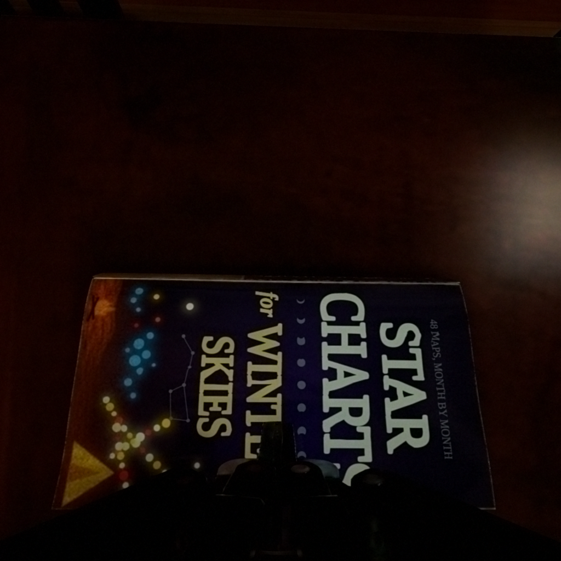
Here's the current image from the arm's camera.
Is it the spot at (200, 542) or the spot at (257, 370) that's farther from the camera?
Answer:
spot at (257, 370)
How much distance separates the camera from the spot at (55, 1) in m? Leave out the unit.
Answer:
0.447
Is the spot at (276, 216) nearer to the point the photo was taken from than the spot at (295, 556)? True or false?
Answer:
false
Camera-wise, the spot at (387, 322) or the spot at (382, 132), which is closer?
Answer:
spot at (387, 322)
